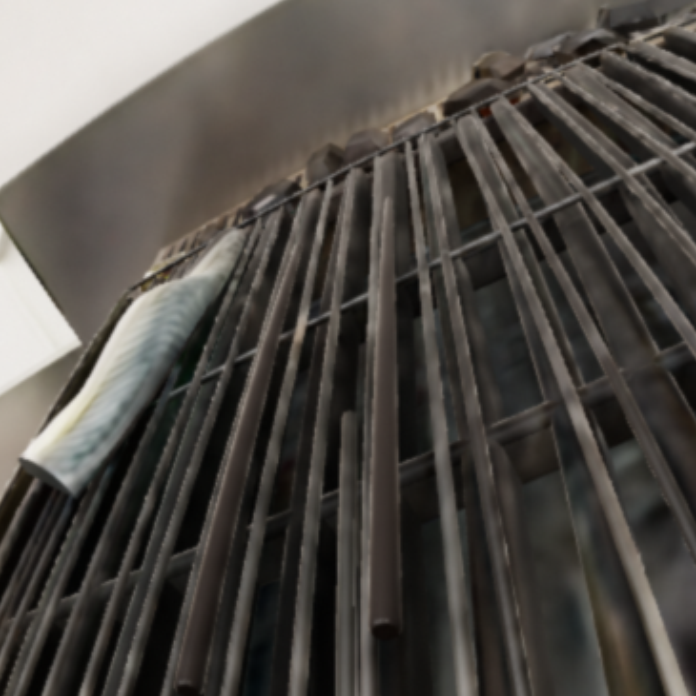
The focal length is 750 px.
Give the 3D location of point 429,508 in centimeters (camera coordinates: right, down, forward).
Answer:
(2.1, 4.1, 18.8)

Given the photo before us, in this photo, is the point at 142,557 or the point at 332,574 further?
the point at 142,557

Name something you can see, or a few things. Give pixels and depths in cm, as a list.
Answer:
- dark grey rock (653, 0): 48.5 cm
- fish fillet (109, 418): 27.2 cm

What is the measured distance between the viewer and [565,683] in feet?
0.55

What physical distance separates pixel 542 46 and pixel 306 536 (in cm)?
51.2

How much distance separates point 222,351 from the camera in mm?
323

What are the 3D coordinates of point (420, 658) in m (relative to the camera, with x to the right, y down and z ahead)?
(0.014, 0.065, 0.147)

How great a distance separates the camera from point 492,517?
0.14 meters

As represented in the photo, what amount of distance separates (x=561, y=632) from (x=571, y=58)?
41.7cm

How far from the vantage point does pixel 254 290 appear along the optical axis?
0.33 metres

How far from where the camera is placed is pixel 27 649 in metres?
0.21

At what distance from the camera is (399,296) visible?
28.2 cm

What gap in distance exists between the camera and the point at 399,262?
0.31 meters

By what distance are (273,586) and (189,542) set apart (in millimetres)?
54

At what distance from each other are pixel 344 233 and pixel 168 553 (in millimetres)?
180

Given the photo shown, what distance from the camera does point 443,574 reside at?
226 mm

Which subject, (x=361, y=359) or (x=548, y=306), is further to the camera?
(x=361, y=359)
